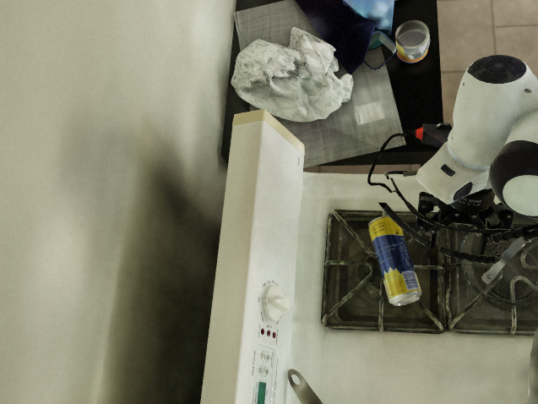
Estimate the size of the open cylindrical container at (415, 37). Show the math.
Physical size ~ 9.5 cm
Opposite edges: (413, 20), (413, 62)
Size in the image = 62 - 20 = 42 px
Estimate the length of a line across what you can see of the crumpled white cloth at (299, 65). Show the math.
Physical size ~ 20.5 cm
Opposite edges: (274, 115), (314, 36)
Size in the image = sqrt((314 - 274)**2 + (115 - 36)**2) = 89 px
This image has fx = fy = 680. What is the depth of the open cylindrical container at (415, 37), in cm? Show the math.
Depth = focal length * physical size / size in the image = 680 * 9.5 / 42 = 153.8 cm
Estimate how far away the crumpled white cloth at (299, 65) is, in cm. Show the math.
Depth = focal length * physical size / size in the image = 680 * 20.5 / 89 = 156.6 cm
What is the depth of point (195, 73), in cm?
142.3
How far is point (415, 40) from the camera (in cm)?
157.7
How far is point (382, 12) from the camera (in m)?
1.608
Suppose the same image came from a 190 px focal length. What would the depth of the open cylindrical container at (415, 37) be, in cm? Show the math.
Depth = focal length * physical size / size in the image = 190 * 9.5 / 42 = 43.0 cm
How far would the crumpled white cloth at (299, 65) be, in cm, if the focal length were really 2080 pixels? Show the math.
Depth = focal length * physical size / size in the image = 2080 * 20.5 / 89 = 479.1 cm
